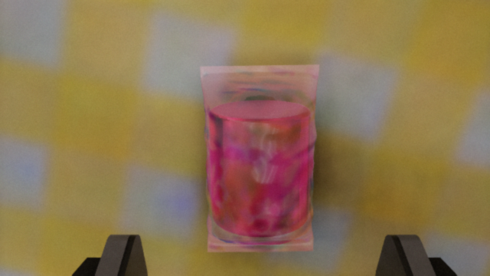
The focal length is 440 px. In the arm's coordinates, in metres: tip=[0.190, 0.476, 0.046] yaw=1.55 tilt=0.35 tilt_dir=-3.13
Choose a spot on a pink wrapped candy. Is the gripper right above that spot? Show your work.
Pink wrapped candy: pixel (256, 109)
Going straight down, the gripper lands at: (261, 235)
Error right in the picture ≈ -0.002 m
Error up in the picture ≈ 0.036 m
Picture right, in the arm's axes = (cos(yaw), sin(yaw)) = (cos(1.55), sin(1.55)) = (0.021, 1.000)
Picture up, in the arm's axes = (-sin(yaw), cos(yaw)) = (-1.000, 0.021)
Move = error right × picture right + error up × picture up = -0.002 × (0.021, 1.000) + 0.036 × (-1.000, 0.021) = (-0.036, -0.001) m
Goal = tip + move = (0.190, 0.476) + (-0.036, -0.001) = (0.154, 0.475) m
Distance to move = √((-0.036)² + (-0.001)²) = 0.036 m
Lined up (within 0.02 m)? 0.036 ≥ 0.02, so no
